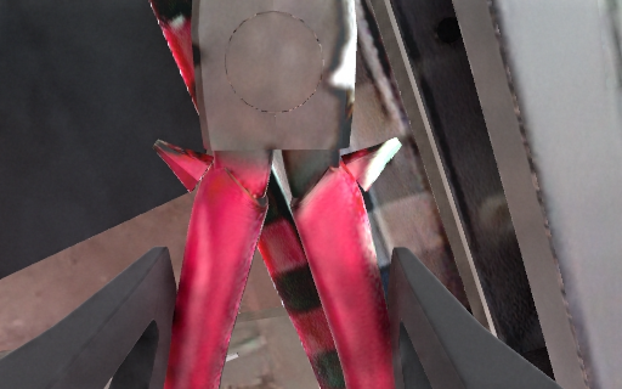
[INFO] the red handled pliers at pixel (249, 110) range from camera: 9.4 centimetres.
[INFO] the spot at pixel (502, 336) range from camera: 24.4 centimetres.
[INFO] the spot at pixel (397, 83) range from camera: 24.3 centimetres.
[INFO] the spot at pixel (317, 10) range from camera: 9.0 centimetres.
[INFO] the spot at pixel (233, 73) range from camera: 9.2 centimetres.
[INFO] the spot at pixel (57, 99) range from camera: 55.0 centimetres.
